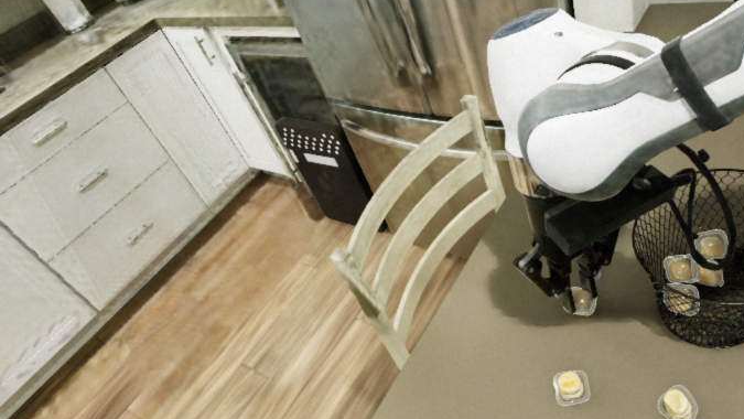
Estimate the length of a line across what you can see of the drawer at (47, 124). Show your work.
Physical size ≈ 15.6 cm
Opposite edges: (37, 110), (64, 147)
Size in the image = √((64 - 37)² + (147 - 110)²) = 46 px
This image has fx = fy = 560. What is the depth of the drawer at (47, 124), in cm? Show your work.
Distance = focal length · physical size / size in the image = 560 · 15.6 / 46 = 189.9 cm
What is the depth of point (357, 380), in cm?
181.4
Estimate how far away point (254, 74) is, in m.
2.166
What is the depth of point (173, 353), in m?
2.145
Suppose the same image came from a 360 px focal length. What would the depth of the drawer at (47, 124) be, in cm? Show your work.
Distance = focal length · physical size / size in the image = 360 · 15.6 / 46 = 122.1 cm
